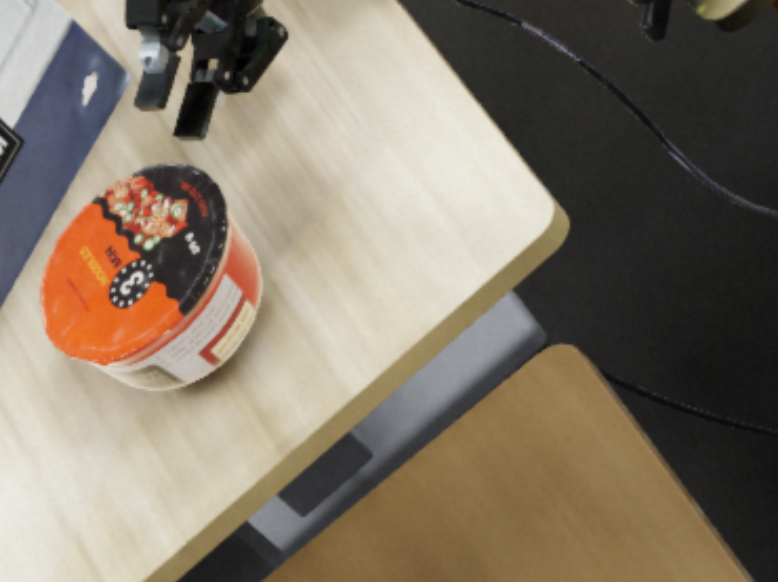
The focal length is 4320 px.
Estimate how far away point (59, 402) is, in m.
2.72
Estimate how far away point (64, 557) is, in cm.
263.6
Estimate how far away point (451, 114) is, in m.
2.66
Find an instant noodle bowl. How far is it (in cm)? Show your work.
Pixel: (158, 240)
Endpoints: (49, 340), (243, 233)
Span in the image = √((243 - 49)² + (340 - 233)²) = 222 px
True span ≈ 13.6 cm
Distance from the camera = focal length × true span / span in the image = 4320 × 13.6 / 222 = 264.6 cm
